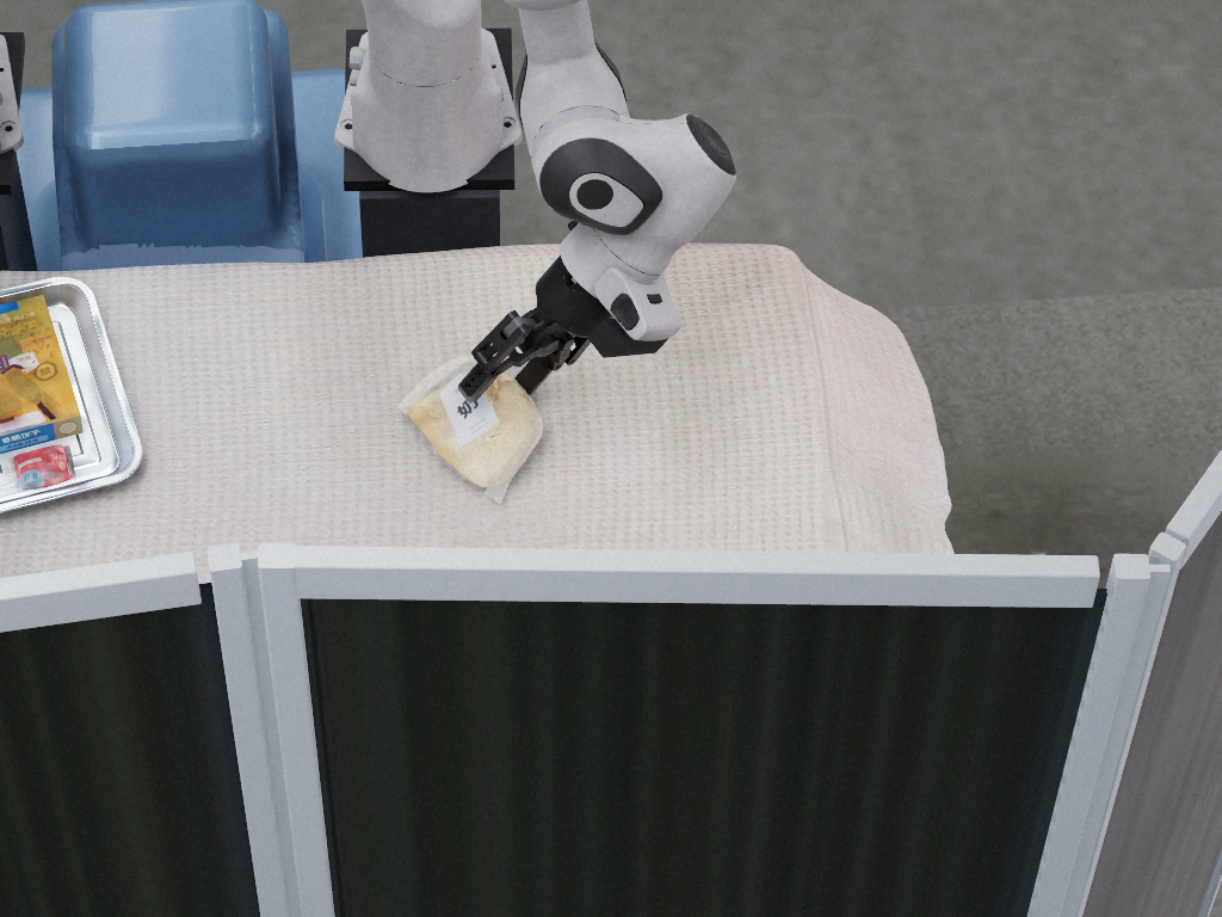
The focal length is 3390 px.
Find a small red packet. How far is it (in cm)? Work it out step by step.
Pixel: (53, 463)
Edge pixels: (12, 476), (72, 460)
Size in the image = sqrt((72 - 12)^2 + (476 - 460)^2) = 62 px
True size: about 5.8 cm
Distance = focal length * true size / size in the image = 3390 * 5.8 / 62 = 317.1 cm
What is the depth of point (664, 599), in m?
1.953
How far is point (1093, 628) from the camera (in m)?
1.991
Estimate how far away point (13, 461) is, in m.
3.181
